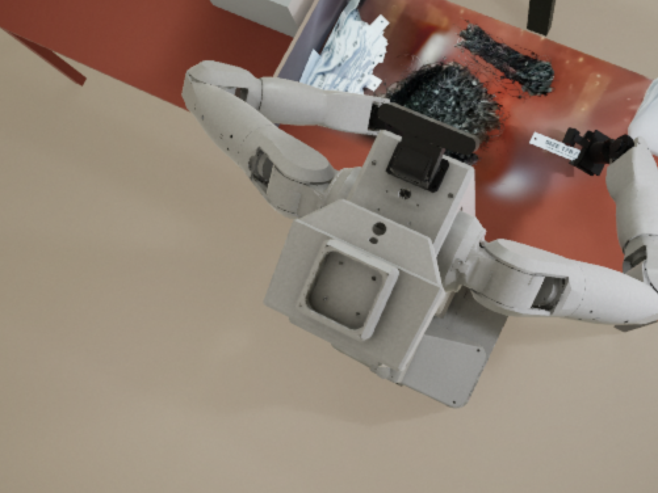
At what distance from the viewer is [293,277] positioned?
1.39m

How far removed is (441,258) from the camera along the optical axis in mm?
1471

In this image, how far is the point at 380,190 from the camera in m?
1.46

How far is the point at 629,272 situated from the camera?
175.4 cm

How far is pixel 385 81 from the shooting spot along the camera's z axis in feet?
7.81

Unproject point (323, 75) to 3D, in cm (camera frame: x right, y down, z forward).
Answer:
(-1.5, -49.5, 237.7)

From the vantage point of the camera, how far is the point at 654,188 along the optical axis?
1908 millimetres

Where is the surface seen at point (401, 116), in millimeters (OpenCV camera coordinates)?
(121, -218, 1378)

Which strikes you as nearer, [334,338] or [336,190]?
[334,338]

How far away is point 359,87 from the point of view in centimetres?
237.9

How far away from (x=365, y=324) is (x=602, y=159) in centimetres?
106.6

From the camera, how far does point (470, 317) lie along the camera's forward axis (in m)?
2.76

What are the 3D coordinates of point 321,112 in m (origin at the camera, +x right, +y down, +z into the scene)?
(-0.019, -0.317, 1.940)

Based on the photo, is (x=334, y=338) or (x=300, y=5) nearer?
(x=334, y=338)

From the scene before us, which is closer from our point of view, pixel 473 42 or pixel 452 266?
pixel 452 266

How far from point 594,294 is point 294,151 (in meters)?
0.62

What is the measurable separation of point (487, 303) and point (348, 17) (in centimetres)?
123.4

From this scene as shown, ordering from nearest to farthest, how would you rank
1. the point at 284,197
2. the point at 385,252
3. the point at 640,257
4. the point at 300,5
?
the point at 385,252, the point at 284,197, the point at 640,257, the point at 300,5

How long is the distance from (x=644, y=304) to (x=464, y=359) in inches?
40.56

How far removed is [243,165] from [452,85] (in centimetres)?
89.1

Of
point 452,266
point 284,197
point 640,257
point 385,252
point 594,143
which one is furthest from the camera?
point 594,143

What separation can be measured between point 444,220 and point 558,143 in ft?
3.18

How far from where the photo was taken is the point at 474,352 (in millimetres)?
2620
